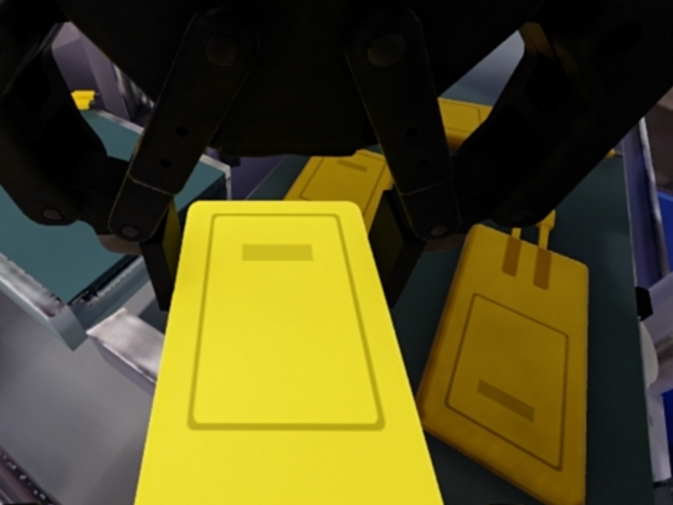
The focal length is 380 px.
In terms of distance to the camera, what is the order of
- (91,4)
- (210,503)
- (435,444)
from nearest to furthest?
1. (91,4)
2. (210,503)
3. (435,444)

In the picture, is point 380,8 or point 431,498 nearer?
point 380,8

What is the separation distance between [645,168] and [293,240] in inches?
25.81

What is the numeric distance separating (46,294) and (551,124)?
0.844 ft

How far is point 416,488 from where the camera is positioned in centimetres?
9.7

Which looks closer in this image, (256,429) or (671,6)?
(671,6)

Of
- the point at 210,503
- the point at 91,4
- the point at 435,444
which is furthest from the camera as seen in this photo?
the point at 435,444

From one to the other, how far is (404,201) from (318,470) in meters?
0.064

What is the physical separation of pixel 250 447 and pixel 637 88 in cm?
10.7

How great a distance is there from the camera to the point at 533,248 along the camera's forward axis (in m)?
0.279

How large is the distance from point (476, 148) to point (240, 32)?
0.082 metres

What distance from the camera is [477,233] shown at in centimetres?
27.9

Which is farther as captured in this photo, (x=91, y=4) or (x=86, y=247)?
(x=86, y=247)

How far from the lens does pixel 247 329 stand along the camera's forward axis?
109 mm

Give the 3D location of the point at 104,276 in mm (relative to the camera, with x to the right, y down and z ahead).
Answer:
(-151, 15, 218)

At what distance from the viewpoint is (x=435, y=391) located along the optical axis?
8.17 inches

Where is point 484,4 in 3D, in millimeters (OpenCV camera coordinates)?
(23, -41, 63)

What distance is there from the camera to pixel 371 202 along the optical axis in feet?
0.920

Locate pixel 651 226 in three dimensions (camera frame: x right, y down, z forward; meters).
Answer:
(0.354, -0.044, 0.547)

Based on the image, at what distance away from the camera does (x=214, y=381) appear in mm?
99

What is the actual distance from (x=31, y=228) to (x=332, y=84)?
264 millimetres

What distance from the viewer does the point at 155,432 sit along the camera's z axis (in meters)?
0.090

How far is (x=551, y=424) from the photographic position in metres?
0.211
